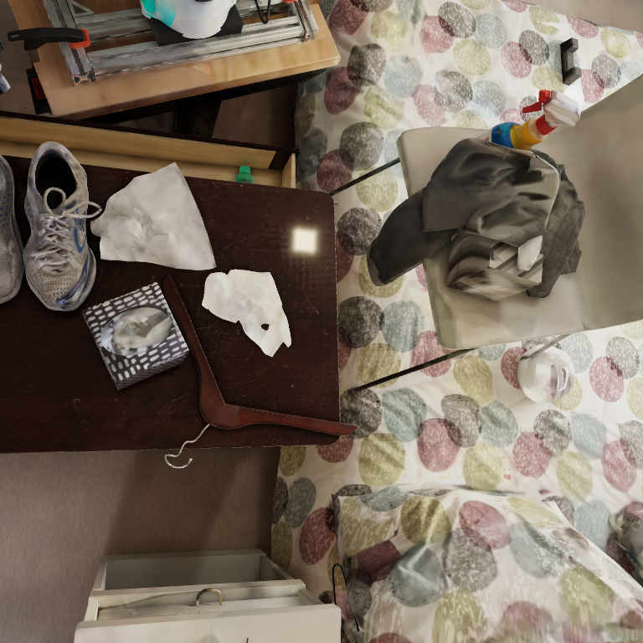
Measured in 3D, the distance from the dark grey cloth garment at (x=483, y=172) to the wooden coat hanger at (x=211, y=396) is 59.8 centimetres.
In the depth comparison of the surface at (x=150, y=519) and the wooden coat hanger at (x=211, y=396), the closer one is the wooden coat hanger at (x=211, y=396).
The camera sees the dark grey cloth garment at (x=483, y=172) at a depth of 99.2 centimetres.
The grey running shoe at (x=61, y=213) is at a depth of 88.7 centimetres.
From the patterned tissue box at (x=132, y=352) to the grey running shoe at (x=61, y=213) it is 24.1 centimetres.
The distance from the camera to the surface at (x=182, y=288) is 101.6 centimetres.
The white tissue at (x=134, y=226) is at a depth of 98.1 centimetres.
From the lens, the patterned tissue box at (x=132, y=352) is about 86.2 centimetres away.
